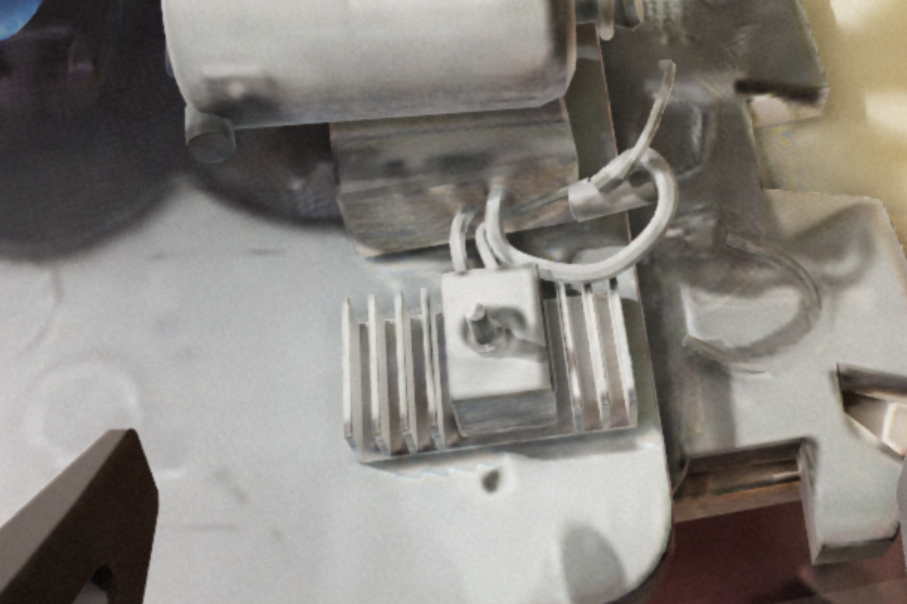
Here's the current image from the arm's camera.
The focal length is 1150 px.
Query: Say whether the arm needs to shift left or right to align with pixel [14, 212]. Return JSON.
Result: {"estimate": "left"}
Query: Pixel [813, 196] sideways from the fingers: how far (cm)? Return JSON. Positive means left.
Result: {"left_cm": -9.6}
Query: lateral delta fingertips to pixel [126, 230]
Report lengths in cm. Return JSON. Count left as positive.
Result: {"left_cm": 14.5}
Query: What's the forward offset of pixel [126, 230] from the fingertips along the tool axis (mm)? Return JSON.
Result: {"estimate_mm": 216}
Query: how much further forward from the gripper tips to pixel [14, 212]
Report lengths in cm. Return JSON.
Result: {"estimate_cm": 22.4}
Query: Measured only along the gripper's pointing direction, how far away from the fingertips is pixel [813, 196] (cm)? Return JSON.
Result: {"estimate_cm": 23.8}
